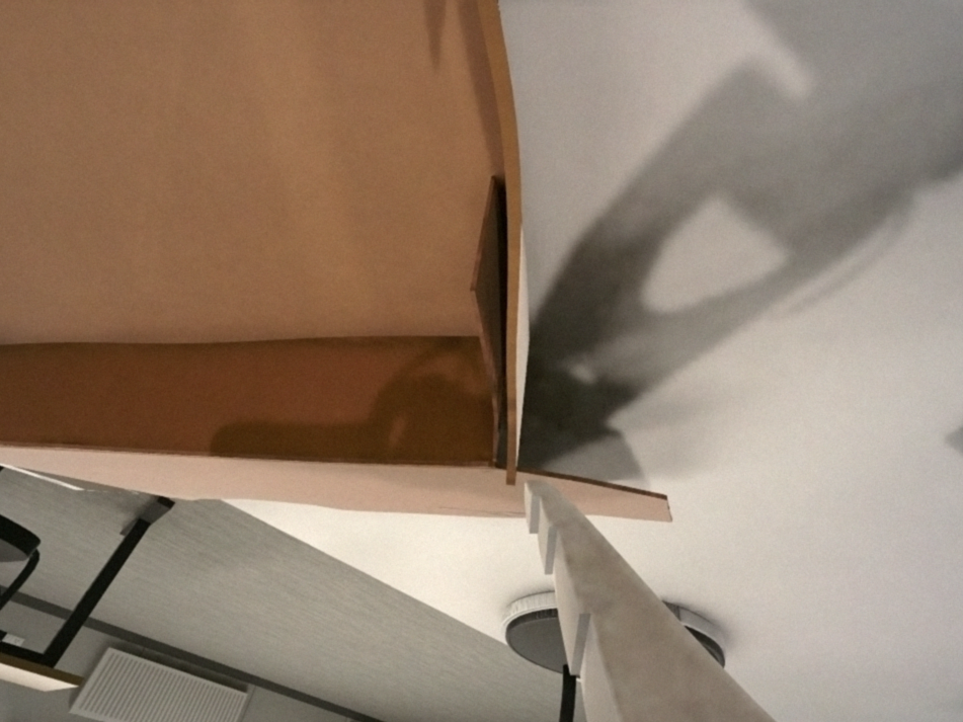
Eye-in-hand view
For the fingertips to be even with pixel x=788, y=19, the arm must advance 54 mm.
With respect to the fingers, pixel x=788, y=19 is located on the right.
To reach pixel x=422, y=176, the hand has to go left.
